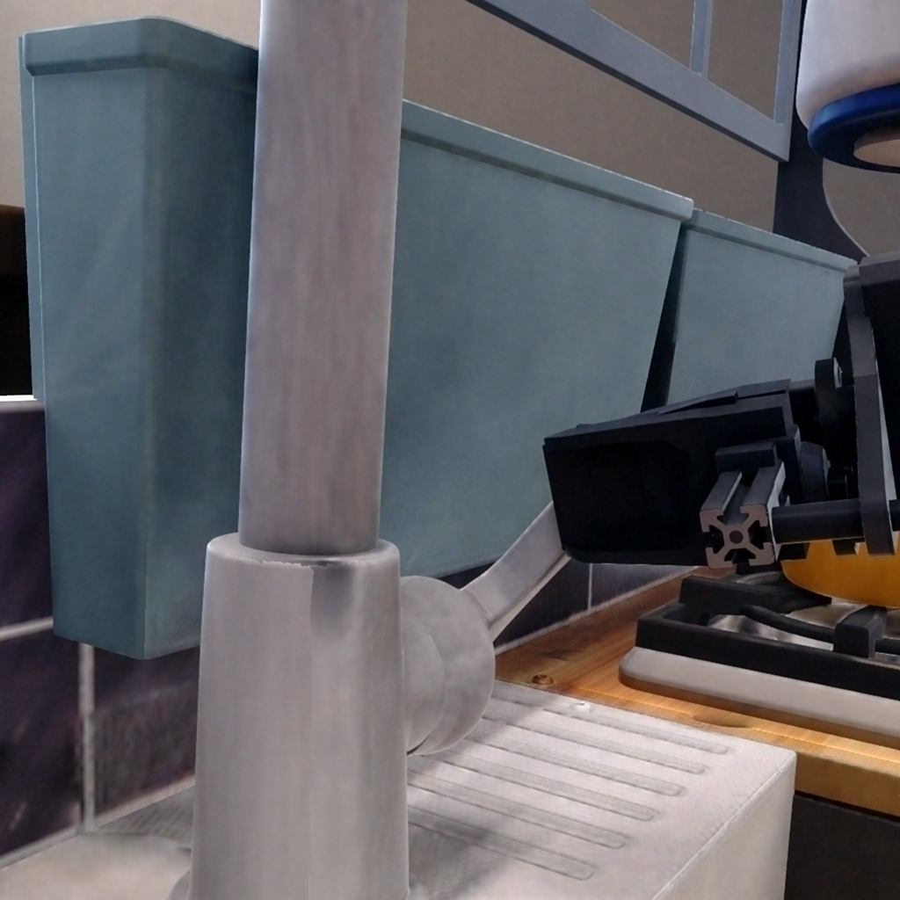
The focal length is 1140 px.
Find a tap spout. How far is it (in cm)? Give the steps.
Pixel: (285, 453)
Edges: (249, 273), (392, 279)
Apparent size = sqrt((392 - 249)^2 + (279 - 273)^2) = 143 px
Real size: about 2.5 cm
Distance = focal length * real size / apparent size = 1140 * 2.5 / 143 = 19.9 cm
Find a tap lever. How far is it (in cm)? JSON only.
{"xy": [509, 587], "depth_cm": 24.4}
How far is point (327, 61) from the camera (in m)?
0.189
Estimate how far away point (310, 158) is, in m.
0.191
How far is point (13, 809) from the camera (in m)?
0.235
